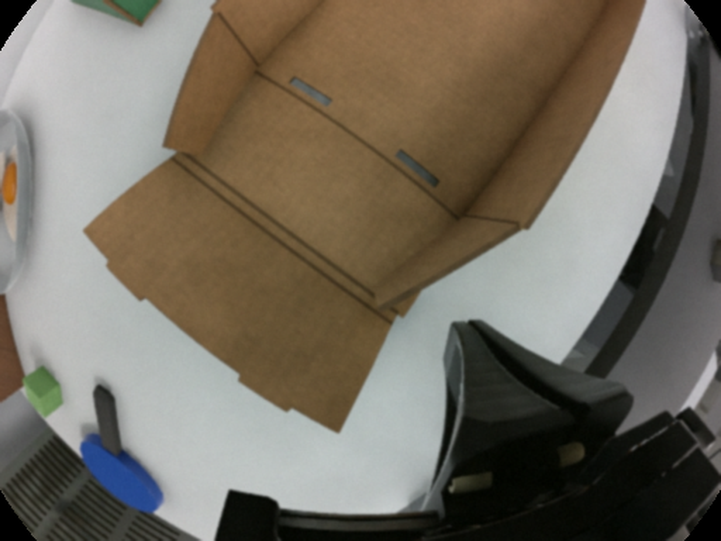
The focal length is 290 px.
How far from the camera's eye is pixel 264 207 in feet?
0.392

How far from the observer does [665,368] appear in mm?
143

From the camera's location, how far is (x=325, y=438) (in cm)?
17.1

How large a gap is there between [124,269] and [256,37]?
115 millimetres

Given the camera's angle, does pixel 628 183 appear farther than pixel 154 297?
Yes

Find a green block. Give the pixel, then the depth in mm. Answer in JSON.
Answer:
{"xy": [51, 381], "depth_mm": 159}

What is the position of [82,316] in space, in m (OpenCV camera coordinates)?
(-0.217, 0.036, 0.151)

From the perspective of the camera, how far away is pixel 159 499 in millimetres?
184

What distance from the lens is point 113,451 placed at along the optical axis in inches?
6.58

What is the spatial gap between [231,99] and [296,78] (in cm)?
3.6

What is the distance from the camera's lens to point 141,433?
0.575 ft

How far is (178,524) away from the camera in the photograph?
0.706 ft

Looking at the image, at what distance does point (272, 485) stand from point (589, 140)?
1.117 ft

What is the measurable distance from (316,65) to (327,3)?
0.044m

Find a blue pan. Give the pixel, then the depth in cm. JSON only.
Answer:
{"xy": [107, 450], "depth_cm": 16.7}

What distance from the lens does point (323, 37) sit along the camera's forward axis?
0.116 meters

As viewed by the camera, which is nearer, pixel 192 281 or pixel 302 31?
pixel 192 281

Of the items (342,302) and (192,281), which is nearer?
(192,281)

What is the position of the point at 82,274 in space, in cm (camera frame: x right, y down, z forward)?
(-20.3, 0.3, 14.4)
